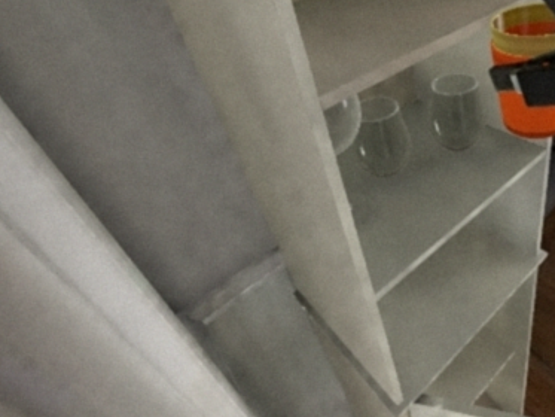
From where the camera sits, does the stemless glass at [456, 113] lie nearer than the surface at [408, 309]? Answer: Yes.
How far back from the lens is the surface at [188, 267]? Tell me briefly. Answer: I'd say 70.2 centimetres.
Need to know the nearer one: the surface at [337, 57] or the surface at [448, 61]. Tell me briefly. Answer: The surface at [337, 57].
Farther one, the surface at [168, 356] or the surface at [319, 72]? Tell me briefly. Answer: It would be the surface at [168, 356].
Tell me the distance from the viewpoint to the surface at [438, 252]. Tell me briefly. Answer: Close to 74.4 centimetres.
